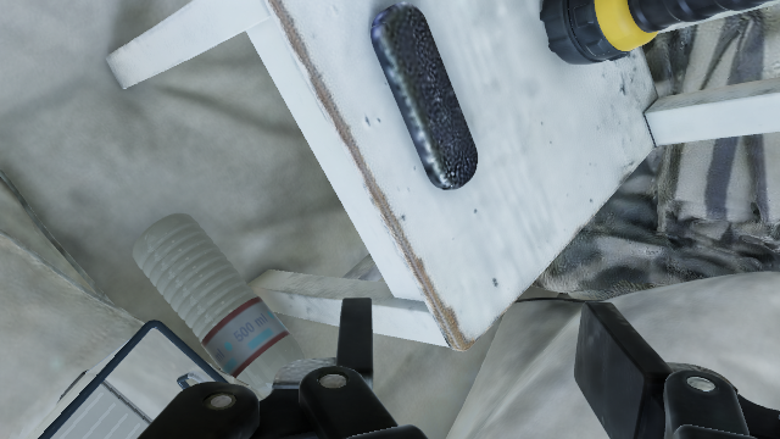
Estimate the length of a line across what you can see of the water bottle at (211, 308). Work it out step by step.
Physical size ~ 5.8 cm
Edge pixels: (189, 327), (244, 281)
Size in pixels = sqrt((244 - 189)**2 + (327 - 281)**2) = 72 px
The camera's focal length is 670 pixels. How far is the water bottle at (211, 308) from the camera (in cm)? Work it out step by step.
Depth = focal length * physical size / size in pixels = 670 * 5.8 / 72 = 54.0 cm
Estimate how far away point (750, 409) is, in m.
0.123
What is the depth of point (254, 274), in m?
0.635
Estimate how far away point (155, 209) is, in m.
0.572
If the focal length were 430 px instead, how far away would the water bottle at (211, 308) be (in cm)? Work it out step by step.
Depth = focal length * physical size / size in pixels = 430 * 5.8 / 72 = 34.6 cm
